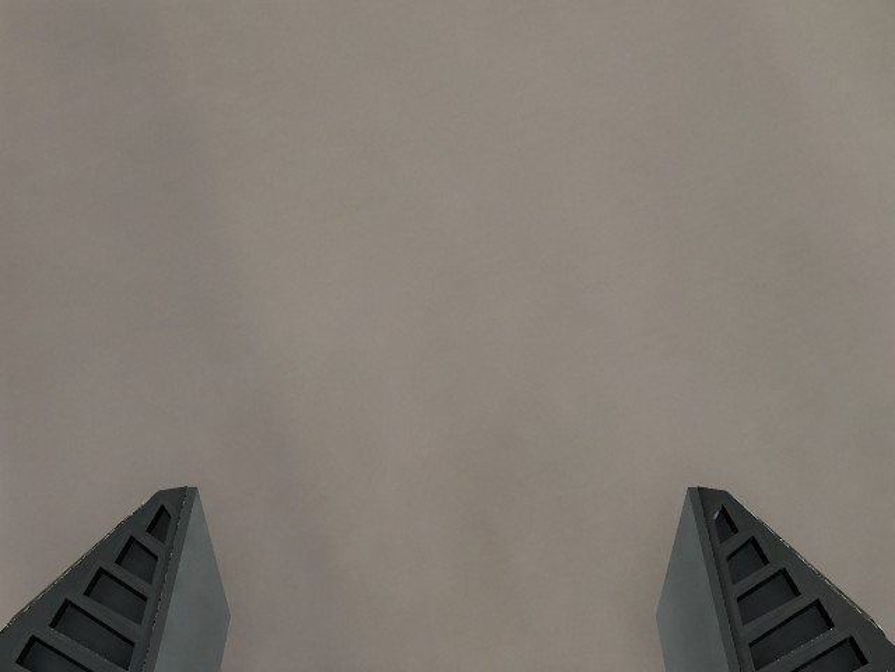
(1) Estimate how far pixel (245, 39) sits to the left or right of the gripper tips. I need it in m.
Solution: left by 0.041
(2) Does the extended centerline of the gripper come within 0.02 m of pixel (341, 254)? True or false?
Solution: False.
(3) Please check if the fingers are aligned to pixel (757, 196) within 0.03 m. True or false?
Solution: False.
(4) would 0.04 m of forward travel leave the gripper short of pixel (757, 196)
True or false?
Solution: True.
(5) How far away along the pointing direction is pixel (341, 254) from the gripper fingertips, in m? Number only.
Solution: 0.084
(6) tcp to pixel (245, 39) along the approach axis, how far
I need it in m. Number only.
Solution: 0.121
